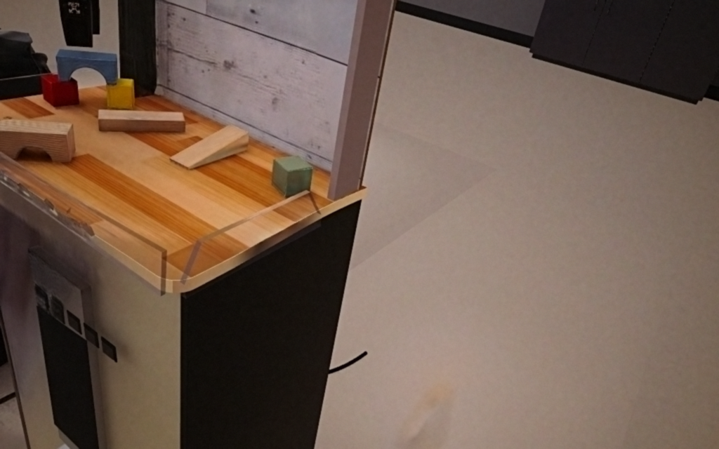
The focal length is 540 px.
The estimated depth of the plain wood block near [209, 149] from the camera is 23 inches.
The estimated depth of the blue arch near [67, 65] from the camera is 24 inches.
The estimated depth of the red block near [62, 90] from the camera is 25 inches.
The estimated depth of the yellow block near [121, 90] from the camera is 25 inches.
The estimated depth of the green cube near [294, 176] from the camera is 21 inches.
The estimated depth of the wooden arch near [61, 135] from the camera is 20 inches.
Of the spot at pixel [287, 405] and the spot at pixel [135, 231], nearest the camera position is the spot at pixel [135, 231].
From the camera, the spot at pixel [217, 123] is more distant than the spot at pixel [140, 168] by 5 inches.
